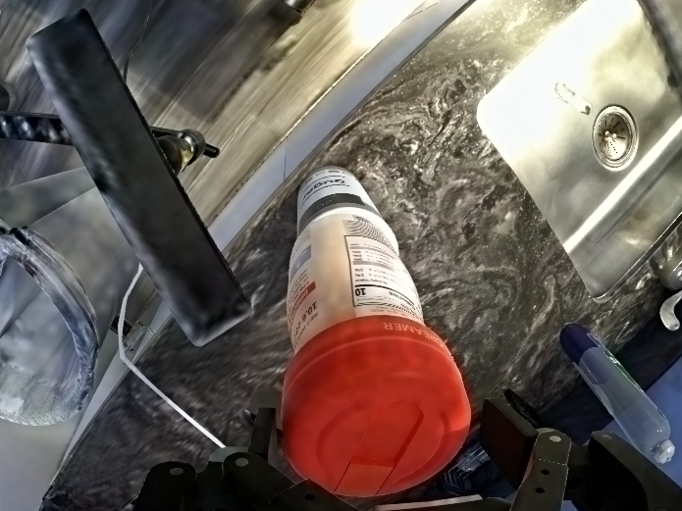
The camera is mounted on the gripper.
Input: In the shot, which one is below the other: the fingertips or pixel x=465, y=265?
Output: the fingertips
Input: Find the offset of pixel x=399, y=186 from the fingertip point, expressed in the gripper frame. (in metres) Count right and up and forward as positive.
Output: 0.080, 0.131, 0.300
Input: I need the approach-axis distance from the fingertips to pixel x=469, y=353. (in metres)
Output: 0.380
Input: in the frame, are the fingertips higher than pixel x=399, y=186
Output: no
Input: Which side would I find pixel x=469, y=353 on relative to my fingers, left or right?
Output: right
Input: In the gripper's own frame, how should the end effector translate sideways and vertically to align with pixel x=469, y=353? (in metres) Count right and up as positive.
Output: 0.216, -0.094
